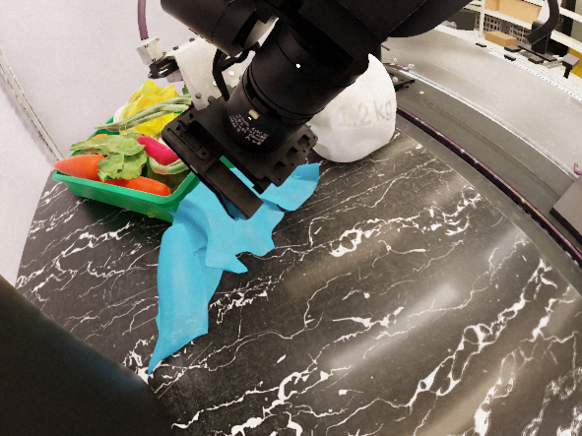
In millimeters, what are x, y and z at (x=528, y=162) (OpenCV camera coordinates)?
(340, -78, 314)

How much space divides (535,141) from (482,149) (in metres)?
0.124

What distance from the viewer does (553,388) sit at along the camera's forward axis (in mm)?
149

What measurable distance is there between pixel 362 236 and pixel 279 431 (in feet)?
0.671

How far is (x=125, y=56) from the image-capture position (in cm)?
58.5

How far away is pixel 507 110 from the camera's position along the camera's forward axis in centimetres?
40.5

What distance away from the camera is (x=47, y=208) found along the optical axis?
1.525 feet

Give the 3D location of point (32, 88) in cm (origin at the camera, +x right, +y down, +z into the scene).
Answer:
(-68.5, -34.2, 49.4)

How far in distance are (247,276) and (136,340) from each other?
14.1 cm

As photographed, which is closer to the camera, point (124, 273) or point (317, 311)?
point (317, 311)

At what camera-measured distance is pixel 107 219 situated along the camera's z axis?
1.290 feet

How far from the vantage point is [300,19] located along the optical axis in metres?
0.124

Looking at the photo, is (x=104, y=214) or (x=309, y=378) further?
(x=104, y=214)

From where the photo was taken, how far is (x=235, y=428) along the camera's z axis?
19.3 cm

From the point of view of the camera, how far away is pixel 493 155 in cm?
33.8

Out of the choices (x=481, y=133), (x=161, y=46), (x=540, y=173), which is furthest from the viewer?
(x=481, y=133)

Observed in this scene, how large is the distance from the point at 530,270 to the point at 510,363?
10.5 cm
